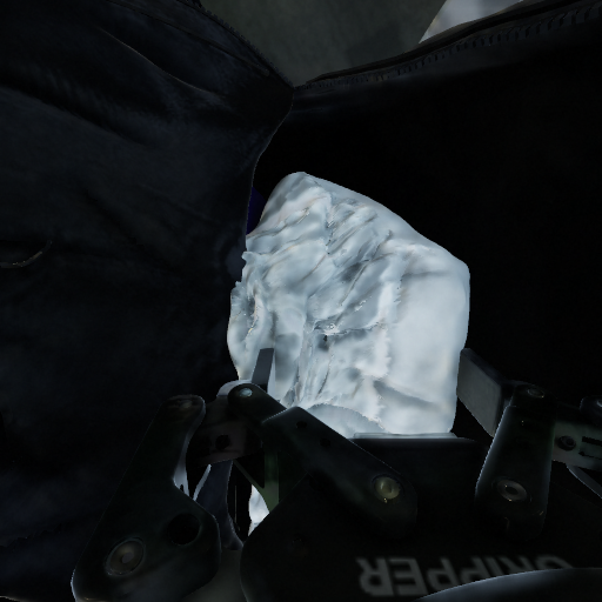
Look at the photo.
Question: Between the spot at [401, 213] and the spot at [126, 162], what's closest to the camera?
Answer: spot at [126, 162]

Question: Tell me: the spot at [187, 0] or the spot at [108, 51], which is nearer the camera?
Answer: spot at [108, 51]

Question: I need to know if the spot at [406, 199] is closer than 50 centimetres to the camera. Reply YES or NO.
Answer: YES

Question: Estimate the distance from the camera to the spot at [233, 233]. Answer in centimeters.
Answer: 15.4

